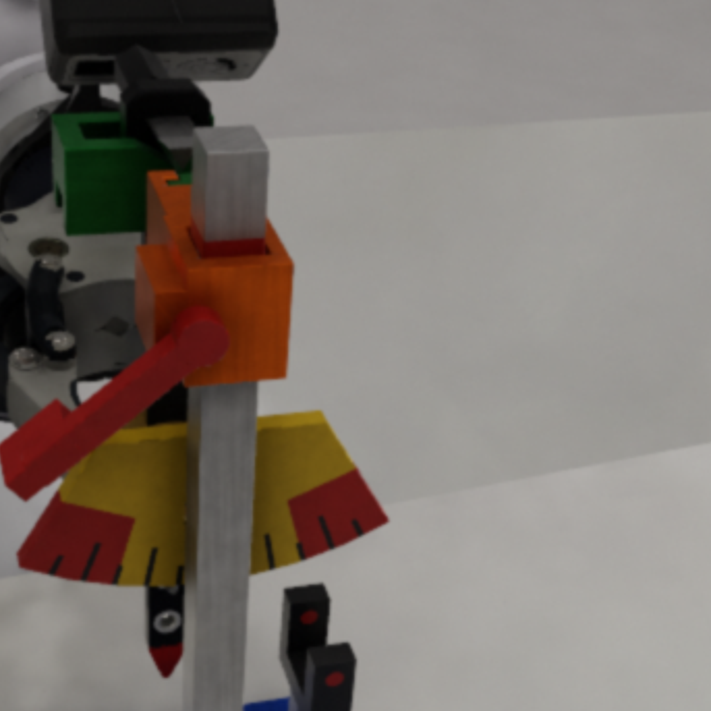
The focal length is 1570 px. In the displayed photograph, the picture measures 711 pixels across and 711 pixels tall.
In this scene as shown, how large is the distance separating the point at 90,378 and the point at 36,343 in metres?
0.118

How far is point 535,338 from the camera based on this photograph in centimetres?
231.2

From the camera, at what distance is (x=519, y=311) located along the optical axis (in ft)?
7.803

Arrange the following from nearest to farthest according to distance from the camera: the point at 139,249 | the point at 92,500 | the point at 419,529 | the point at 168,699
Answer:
the point at 139,249, the point at 92,500, the point at 168,699, the point at 419,529

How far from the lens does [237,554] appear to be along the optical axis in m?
0.394

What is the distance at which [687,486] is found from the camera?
0.754 metres

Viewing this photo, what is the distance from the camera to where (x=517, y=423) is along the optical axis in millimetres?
2108

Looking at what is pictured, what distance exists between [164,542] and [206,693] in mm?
45

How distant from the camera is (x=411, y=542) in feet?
2.296

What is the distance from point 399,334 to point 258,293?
76.34 inches

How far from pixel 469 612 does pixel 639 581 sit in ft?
0.271

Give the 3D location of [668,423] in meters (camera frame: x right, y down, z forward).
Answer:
(0.431, 0.094, 2.142)

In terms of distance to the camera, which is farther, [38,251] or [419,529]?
[419,529]

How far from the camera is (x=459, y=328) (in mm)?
2318

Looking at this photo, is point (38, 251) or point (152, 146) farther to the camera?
point (38, 251)

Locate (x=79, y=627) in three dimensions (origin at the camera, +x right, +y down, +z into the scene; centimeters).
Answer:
(-11.2, 11.0, 63.5)

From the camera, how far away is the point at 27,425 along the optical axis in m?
0.358
